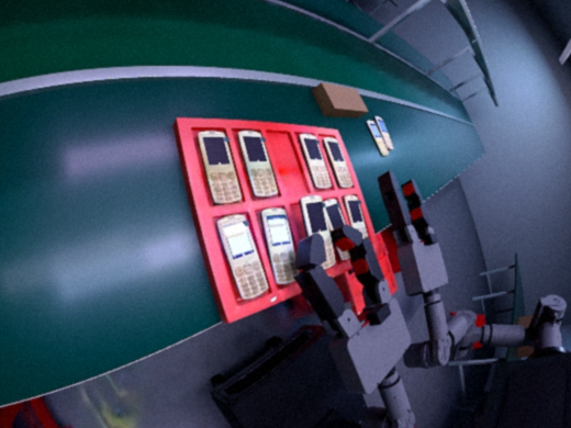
Input: Which one is less deep in the scene, pixel x=110, y=119 or pixel x=421, y=255?
Output: Pixel x=110, y=119 is the nearer one.
Input: Can you tell how far pixel x=406, y=149 is from the camera?
Output: Pixel x=406, y=149 sits about 1.053m away.
Input: So is pixel x=205, y=180 further from the camera than 0.61m, would you say? Answer yes or no.
Output: No.
Input: Looking at this photo, would you say the red slotted tray located at x=297, y=182 is nearer to the camera than pixel x=38, y=128? Answer yes or no.
Output: No.
